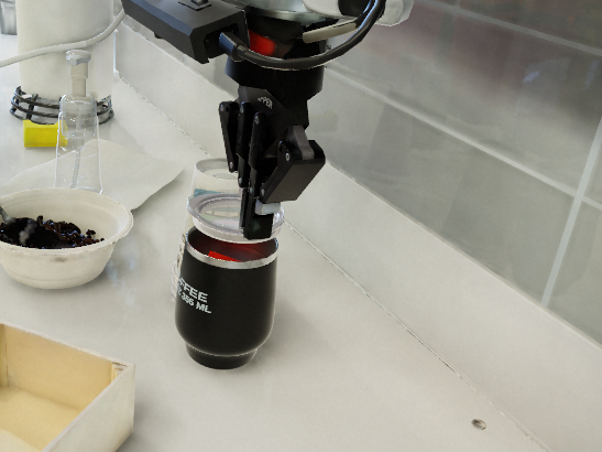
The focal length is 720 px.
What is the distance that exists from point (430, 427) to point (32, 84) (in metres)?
0.849

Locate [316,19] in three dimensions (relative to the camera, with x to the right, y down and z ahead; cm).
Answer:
(1.1, -14.2, 49.6)

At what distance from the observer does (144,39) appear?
4.432 ft

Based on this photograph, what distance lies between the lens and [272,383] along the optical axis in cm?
63.8

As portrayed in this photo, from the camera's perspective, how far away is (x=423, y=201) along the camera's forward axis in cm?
72.6

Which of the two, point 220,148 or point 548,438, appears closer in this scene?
point 548,438

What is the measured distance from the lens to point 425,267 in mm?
724

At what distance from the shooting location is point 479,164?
0.655 metres

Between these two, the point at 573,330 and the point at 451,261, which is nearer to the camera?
the point at 573,330

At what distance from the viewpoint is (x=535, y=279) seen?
0.614 metres

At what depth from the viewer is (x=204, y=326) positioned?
0.610 meters

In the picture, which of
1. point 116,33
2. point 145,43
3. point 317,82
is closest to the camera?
point 317,82

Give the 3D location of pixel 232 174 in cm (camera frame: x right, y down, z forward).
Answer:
(-6.6, -5.0, 70.2)

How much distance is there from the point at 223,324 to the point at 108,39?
0.722 metres

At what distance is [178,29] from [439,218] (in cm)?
37.0

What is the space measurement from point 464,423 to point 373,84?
1.179 ft

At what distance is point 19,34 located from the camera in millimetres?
1126
